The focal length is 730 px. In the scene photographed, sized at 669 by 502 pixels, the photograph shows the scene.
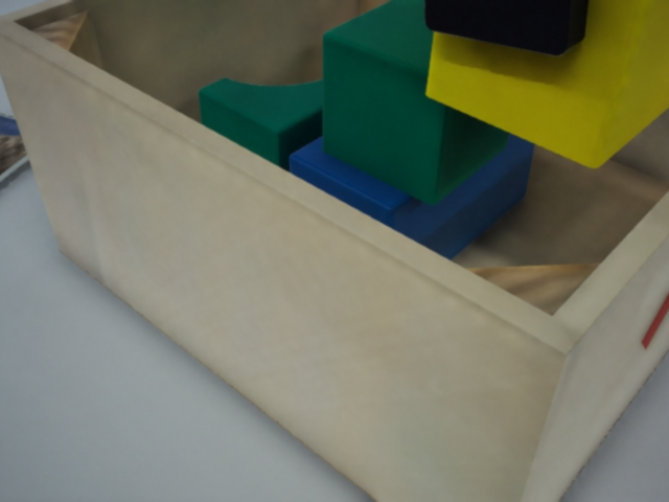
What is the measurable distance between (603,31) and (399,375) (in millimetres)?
55

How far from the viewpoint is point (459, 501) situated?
0.115m

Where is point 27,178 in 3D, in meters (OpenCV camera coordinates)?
(-0.089, -0.021, 0.213)

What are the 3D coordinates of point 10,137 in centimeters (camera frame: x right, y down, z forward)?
(-10.0, -3.5, 22.5)

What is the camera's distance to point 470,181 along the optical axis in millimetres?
167

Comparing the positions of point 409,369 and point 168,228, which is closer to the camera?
point 409,369

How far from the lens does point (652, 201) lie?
197 millimetres

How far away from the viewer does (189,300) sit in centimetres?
14.8

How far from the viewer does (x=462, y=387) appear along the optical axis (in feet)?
0.327

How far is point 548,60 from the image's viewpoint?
9.4cm

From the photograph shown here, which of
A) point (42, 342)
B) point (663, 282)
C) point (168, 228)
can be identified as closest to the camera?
point (663, 282)

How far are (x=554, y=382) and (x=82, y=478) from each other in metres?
0.096

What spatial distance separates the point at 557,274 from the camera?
9.7 centimetres

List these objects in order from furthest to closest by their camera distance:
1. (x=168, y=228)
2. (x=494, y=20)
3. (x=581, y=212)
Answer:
(x=581, y=212) > (x=168, y=228) > (x=494, y=20)

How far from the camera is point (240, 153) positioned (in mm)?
113

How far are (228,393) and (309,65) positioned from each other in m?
0.112

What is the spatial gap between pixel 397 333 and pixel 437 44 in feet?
0.138

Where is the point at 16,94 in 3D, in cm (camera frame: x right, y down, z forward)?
(-6.8, -3.3, 15.5)

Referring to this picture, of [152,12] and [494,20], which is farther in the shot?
[152,12]

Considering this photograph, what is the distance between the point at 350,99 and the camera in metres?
0.146

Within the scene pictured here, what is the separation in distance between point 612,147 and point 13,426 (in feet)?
0.410

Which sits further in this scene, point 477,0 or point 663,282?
point 663,282
